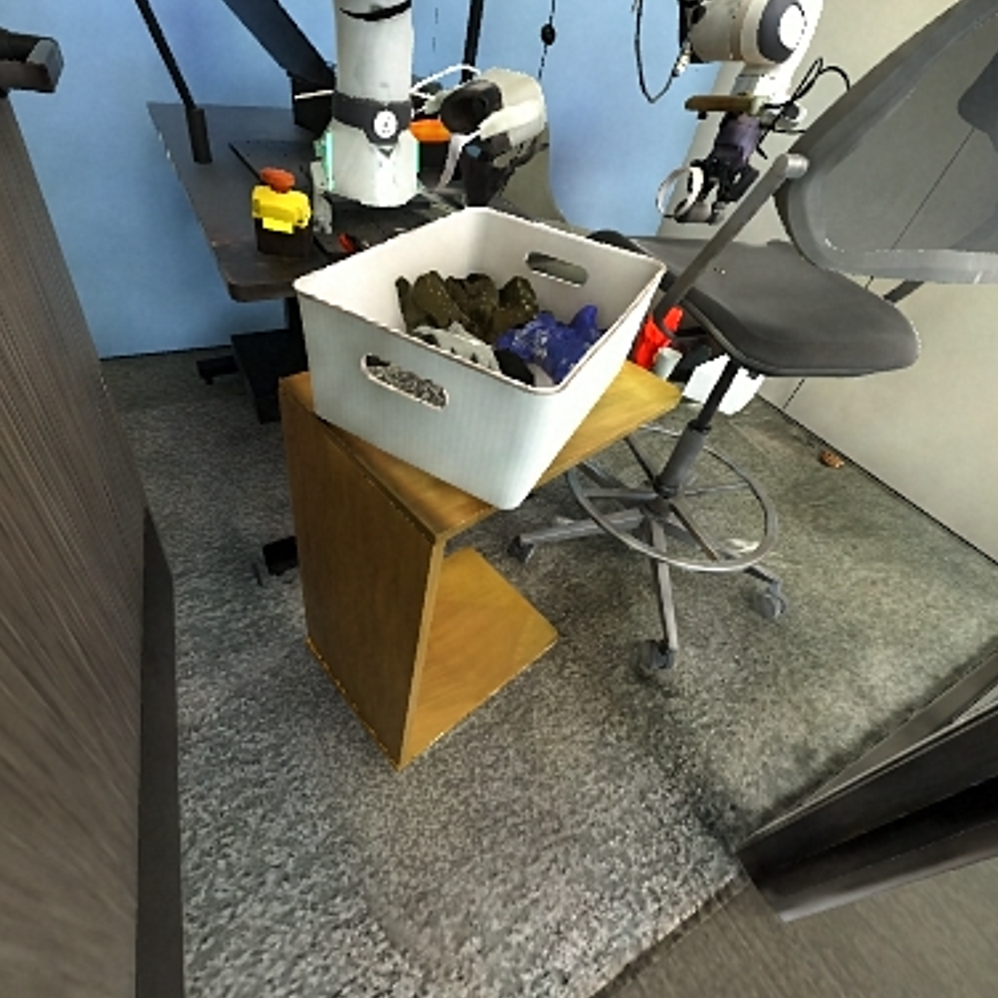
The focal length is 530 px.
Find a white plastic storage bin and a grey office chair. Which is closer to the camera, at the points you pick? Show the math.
White plastic storage bin: pixel (524, 423), depth ≈ 46.3 cm
Grey office chair: pixel (956, 211), depth ≈ 66.0 cm
Comparison: 46.3 < 66.0
Closer: white plastic storage bin
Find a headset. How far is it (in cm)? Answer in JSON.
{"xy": [518, 104], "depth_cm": 84.4}
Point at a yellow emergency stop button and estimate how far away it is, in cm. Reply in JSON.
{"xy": [285, 208], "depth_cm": 72.1}
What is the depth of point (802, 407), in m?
2.06
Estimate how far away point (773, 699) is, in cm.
118.5
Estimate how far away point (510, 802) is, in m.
0.95
